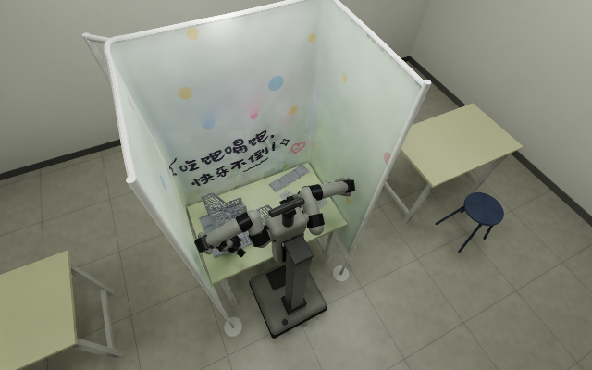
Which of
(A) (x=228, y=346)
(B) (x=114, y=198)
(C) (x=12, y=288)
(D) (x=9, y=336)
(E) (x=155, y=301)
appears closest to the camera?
(D) (x=9, y=336)

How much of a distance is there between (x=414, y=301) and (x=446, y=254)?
1.849 feet

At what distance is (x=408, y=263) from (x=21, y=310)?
9.140 ft

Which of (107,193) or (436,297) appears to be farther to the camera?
(107,193)

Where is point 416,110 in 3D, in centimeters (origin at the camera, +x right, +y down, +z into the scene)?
(45.4, -28.0, 117.6)

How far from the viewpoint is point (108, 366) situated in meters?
2.29

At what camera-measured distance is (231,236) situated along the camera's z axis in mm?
1496

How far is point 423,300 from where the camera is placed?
2636 millimetres

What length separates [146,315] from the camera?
2.50 m

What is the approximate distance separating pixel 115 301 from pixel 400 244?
2505mm

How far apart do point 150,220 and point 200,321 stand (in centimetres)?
108.9

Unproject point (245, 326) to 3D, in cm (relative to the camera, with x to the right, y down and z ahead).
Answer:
(-40.0, 111.8, 247.8)

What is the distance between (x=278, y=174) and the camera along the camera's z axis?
2414 millimetres

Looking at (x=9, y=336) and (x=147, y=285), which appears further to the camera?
(x=147, y=285)

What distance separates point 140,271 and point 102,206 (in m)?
0.84

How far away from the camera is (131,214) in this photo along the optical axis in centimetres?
300.7

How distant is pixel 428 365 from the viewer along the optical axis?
2362 mm

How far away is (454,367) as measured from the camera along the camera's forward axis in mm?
2361

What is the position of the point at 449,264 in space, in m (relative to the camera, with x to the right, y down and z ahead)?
(1.383, 0.714, 2.825)

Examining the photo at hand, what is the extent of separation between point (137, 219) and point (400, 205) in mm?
2515

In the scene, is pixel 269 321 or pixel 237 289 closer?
pixel 269 321

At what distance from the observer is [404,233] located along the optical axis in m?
2.98

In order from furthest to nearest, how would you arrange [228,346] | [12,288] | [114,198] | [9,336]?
1. [114,198]
2. [228,346]
3. [12,288]
4. [9,336]
